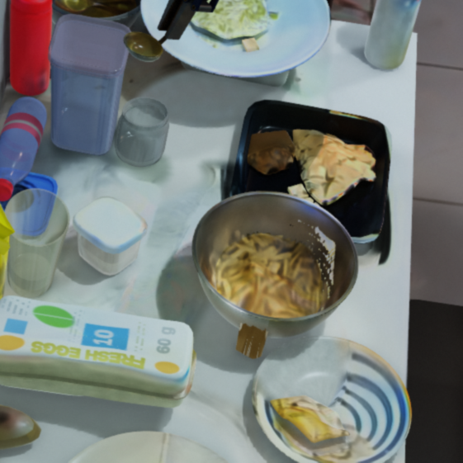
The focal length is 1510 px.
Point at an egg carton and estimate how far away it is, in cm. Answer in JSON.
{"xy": [45, 351], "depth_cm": 180.1}
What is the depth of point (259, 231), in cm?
203.0
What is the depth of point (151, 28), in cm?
213.9
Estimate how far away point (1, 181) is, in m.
2.009
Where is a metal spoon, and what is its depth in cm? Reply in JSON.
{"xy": [141, 49], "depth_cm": 193.9}
